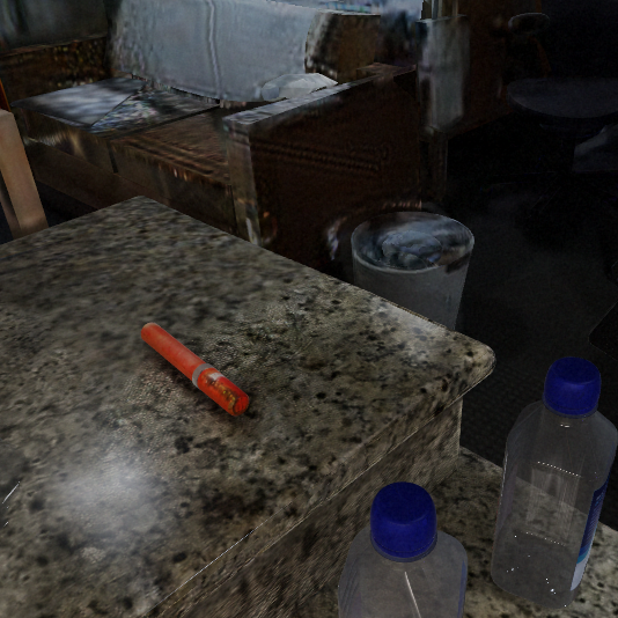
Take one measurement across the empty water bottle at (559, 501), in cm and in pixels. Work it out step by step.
Physical size ~ 6.2 cm
Opposite edges: (500, 486), (600, 512)
Size in pixels = sqrt((600 - 500)**2 + (512 - 486)**2) = 103 px
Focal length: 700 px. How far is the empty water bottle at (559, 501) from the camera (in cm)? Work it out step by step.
Depth = focal length * physical size / size in pixels = 700 * 6.2 / 103 = 42.1 cm
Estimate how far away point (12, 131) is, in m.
0.779
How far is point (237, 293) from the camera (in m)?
0.608
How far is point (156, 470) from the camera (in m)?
0.434
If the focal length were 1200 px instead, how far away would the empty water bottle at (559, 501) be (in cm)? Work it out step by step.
Depth = focal length * physical size / size in pixels = 1200 * 6.2 / 103 = 72.2 cm
